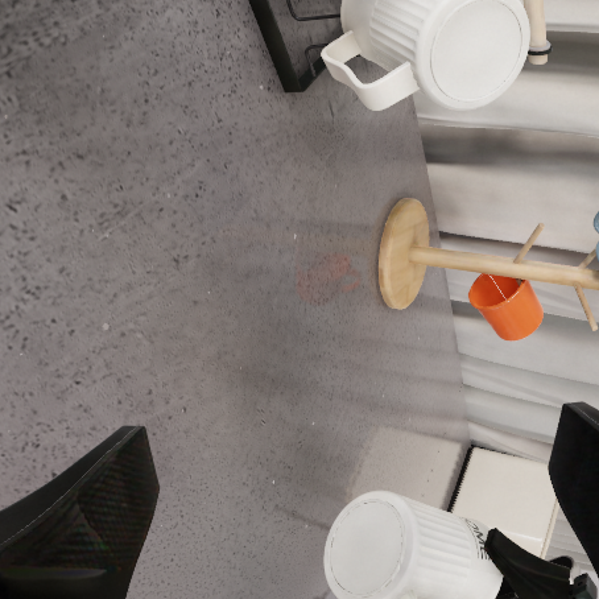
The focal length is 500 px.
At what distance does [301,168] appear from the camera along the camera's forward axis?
0.382 meters

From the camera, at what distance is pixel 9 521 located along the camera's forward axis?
0.071 m

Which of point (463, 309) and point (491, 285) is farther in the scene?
point (463, 309)

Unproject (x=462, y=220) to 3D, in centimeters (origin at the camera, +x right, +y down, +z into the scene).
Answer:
(21.7, -10.6, 64.3)

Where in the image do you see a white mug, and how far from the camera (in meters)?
(418, 574), 0.243 meters

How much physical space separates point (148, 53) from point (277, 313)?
21.5 cm

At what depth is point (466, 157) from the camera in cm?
60.4

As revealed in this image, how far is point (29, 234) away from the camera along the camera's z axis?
20.9 cm

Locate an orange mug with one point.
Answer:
(515,310)

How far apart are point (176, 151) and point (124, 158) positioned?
0.037m

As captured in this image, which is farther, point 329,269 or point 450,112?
point 450,112

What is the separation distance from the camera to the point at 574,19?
364 mm

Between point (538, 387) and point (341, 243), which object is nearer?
point (341, 243)

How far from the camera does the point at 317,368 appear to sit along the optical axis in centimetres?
45.5

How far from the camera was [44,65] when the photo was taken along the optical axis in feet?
0.636

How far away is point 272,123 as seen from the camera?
34.2 cm

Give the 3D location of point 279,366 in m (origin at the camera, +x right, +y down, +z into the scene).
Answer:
(-0.017, 0.053, 0.401)

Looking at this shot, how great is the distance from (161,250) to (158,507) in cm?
16.4

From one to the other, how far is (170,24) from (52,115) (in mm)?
90

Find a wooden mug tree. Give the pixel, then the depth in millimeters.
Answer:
(410, 236), 564 millimeters
